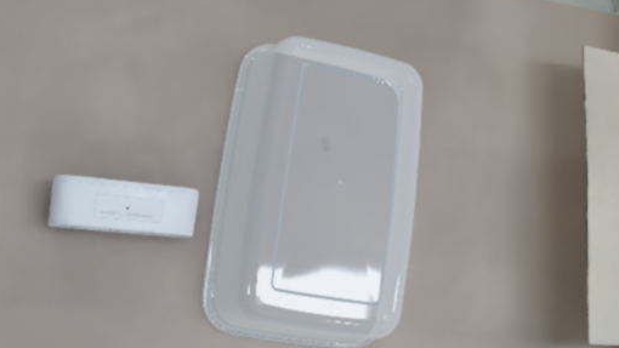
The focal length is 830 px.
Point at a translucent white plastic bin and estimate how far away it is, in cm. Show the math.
Pixel: (341, 153)
Edges: (295, 343), (338, 45)
Apparent span = sqrt((338 - 295)**2 + (343 - 45)**2) = 301 px
True span ~ 31.4 cm
Distance from the camera = focal length * true span / apparent span = 830 * 31.4 / 301 = 86.6 cm
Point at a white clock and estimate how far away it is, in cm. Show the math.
Pixel: (89, 201)
Edges: (51, 200), (196, 213)
Apparent span = sqrt((196 - 51)**2 + (213 - 200)**2) = 146 px
True span ~ 13.6 cm
Distance from the camera = focal length * true span / apparent span = 830 * 13.6 / 146 = 77.3 cm
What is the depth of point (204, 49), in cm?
92.8
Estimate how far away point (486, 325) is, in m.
0.984
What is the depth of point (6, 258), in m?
0.808
